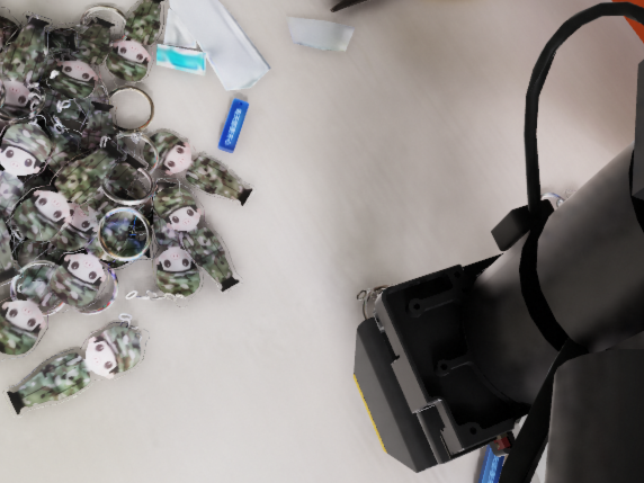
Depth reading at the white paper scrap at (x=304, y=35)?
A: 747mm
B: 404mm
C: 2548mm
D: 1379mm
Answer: B
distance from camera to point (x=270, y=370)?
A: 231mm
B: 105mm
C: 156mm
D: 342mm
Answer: D
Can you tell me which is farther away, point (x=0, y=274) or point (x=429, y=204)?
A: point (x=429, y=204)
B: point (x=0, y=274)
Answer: A
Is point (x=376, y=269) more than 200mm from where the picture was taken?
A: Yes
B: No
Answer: A
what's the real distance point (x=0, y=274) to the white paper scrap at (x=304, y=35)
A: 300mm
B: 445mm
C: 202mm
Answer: C
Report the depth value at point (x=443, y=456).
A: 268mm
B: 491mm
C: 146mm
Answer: A
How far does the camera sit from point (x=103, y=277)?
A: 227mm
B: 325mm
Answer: B
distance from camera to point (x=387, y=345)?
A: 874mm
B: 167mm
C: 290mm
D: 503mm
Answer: C
